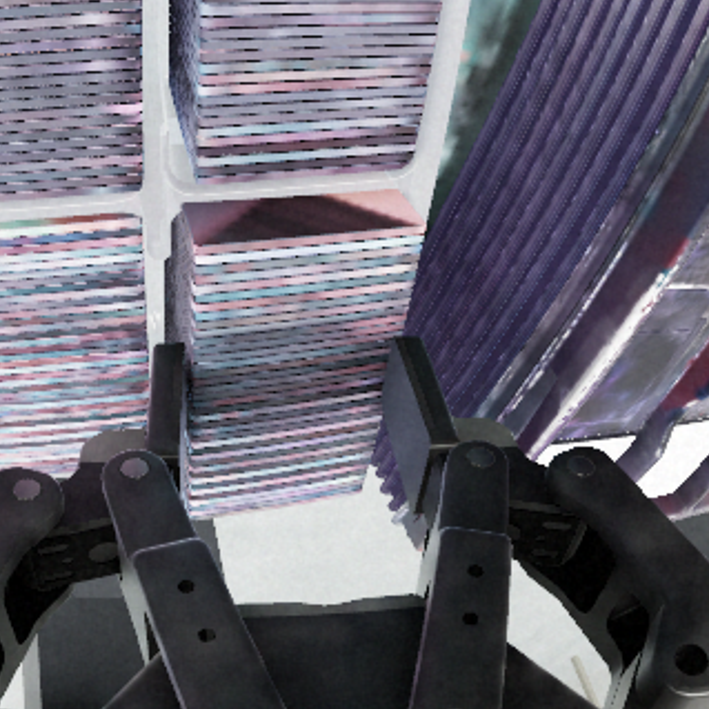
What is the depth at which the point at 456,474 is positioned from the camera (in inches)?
5.30

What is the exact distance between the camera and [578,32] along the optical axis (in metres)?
0.18

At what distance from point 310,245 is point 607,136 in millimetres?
82

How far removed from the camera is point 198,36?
0.412 ft

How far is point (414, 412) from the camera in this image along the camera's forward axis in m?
0.15

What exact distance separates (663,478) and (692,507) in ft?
0.11

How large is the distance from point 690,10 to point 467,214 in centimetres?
9.7

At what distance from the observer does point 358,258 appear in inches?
6.06

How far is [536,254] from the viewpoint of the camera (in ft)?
0.66

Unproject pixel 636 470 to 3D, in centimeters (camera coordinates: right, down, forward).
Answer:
(9.8, 4.3, 25.0)

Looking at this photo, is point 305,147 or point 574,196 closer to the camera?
point 305,147

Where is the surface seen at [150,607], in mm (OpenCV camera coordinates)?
(-27, 37, 101)

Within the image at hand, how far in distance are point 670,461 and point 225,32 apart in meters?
0.23

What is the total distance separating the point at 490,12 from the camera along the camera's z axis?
0.620 feet

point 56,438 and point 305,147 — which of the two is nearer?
point 305,147

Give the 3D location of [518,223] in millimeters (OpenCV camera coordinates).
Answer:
(46, -35, 203)

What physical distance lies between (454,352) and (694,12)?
122mm

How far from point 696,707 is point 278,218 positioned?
11.8 cm

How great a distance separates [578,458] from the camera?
0.452 feet

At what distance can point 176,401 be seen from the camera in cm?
14.7
